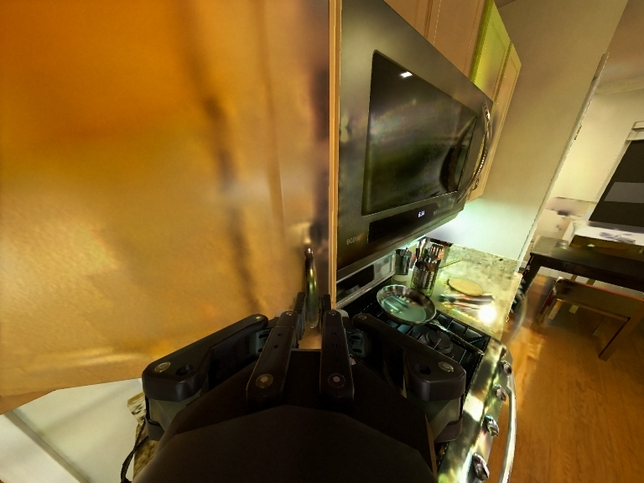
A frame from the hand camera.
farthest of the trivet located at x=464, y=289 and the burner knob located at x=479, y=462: the trivet
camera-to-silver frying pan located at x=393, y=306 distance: 969 mm
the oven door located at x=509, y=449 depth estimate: 552 mm
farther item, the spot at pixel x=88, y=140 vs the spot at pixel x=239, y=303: the spot at pixel x=239, y=303
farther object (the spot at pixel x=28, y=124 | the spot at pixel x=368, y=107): the spot at pixel x=368, y=107
